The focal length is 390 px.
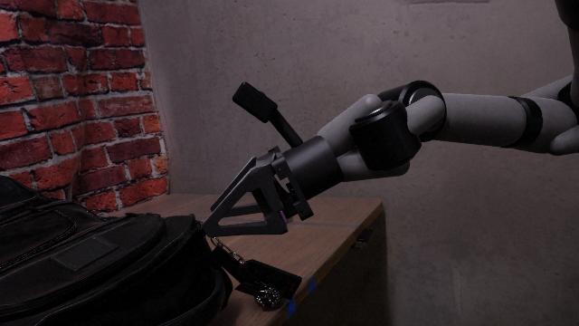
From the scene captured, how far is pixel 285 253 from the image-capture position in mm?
696

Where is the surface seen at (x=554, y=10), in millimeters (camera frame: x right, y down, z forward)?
(534, -308, 781)

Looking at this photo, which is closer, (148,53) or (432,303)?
(432,303)

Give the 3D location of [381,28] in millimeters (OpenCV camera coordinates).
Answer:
(223, -327, 941)

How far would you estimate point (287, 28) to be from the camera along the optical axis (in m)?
1.056

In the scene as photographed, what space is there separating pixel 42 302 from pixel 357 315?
3.021 feet

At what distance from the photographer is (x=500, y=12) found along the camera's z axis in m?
0.823

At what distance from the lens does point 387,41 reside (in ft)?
3.080

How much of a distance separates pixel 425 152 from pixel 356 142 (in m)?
0.620

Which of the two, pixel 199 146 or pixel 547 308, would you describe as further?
pixel 199 146

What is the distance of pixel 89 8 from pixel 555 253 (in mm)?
1357

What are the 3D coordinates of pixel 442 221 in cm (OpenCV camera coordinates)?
(37.2, 14.2, 93.9)

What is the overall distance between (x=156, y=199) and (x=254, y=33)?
61.6cm

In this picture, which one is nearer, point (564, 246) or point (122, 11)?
point (564, 246)

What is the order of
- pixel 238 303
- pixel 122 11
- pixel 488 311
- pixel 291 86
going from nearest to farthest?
pixel 238 303 < pixel 488 311 < pixel 291 86 < pixel 122 11

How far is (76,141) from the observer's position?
1044 mm

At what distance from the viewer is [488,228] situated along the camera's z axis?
0.895m

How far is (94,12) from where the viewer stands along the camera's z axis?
1.142 meters

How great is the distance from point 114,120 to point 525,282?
3.918 ft

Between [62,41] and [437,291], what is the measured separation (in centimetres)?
117.1

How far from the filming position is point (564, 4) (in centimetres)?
35.0

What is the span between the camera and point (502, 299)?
0.902 m

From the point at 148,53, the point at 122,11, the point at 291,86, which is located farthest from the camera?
the point at 148,53
